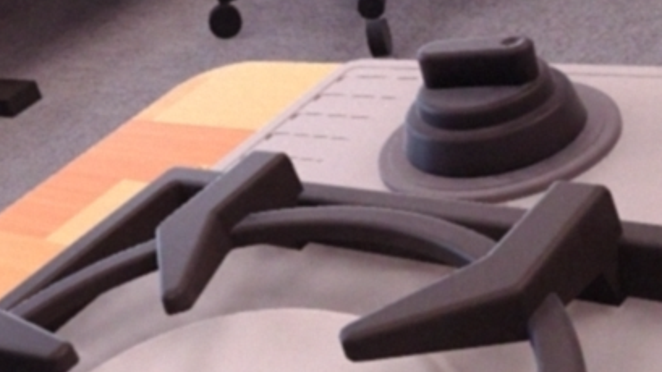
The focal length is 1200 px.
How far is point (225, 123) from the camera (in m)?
0.329
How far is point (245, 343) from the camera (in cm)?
19.8
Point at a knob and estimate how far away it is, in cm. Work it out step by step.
Pixel: (494, 112)
Opposite edges: (409, 106), (585, 106)
Size in the image = 585 - 409 = 176 px
Actual size ≈ 3.5 cm
Distance = focal length · actual size / size in the image = 1200 · 3.5 / 176 = 23.9 cm
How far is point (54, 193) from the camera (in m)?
0.324
